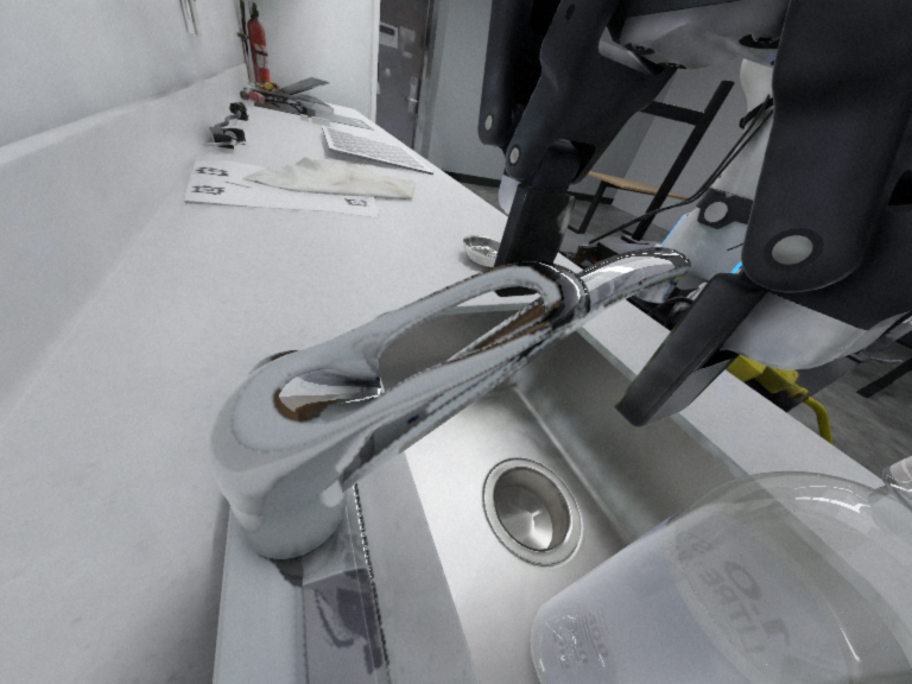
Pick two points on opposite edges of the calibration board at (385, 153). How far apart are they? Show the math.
Actual span ≈ 29.5 cm
Opposite edges: (325, 138), (421, 162)
Apparent span = √((421 - 325)² + (162 - 138)²) = 99 px
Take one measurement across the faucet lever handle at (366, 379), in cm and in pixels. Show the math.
Actual span ≈ 11.8 cm
Opposite edges: (216, 480), (546, 261)
Apparent span = √((546 - 216)² + (480 - 261)²) = 396 px
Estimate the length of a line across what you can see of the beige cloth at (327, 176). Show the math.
Actual span ≈ 33.6 cm
Opposite edges: (259, 171), (415, 184)
Apparent span = √((415 - 259)² + (184 - 171)²) = 157 px
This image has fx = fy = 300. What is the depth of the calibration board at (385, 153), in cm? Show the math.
Depth = focal length · actual span / apparent span = 300 · 29.5 / 99 = 89.4 cm
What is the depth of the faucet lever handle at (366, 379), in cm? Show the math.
Depth = focal length · actual span / apparent span = 300 · 11.8 / 396 = 8.9 cm
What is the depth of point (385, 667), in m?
0.115
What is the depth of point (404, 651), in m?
0.130
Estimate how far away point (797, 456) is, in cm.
28.3
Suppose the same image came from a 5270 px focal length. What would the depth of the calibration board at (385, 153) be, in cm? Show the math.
Depth = focal length · actual span / apparent span = 5270 · 29.5 / 99 = 1570.4 cm
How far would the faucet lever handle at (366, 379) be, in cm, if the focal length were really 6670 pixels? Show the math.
Depth = focal length · actual span / apparent span = 6670 · 11.8 / 396 = 198.8 cm
